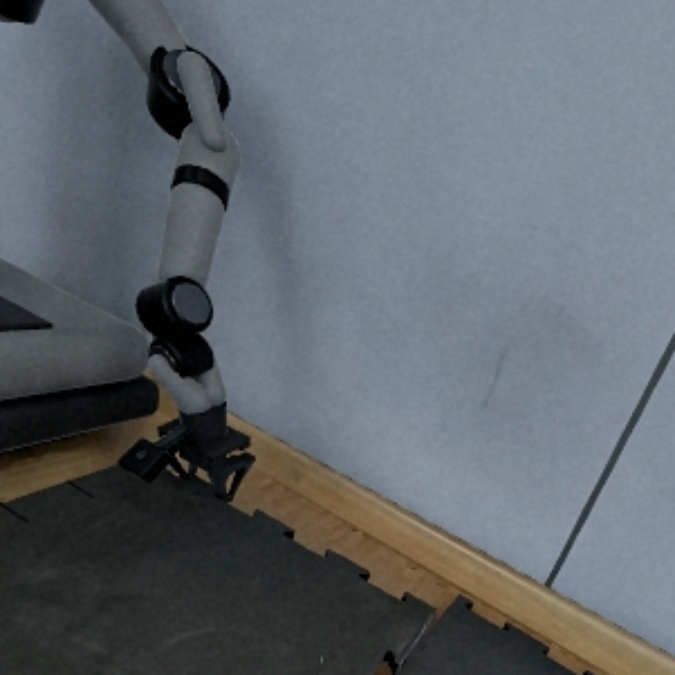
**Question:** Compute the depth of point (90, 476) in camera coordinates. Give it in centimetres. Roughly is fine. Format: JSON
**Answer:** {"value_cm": 70}

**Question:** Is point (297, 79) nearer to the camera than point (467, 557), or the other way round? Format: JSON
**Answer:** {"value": "point (467, 557)"}

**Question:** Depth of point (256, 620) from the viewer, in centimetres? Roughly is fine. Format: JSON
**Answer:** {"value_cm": 49}

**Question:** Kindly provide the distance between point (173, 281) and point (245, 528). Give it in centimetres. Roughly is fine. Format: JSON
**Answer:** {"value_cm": 31}

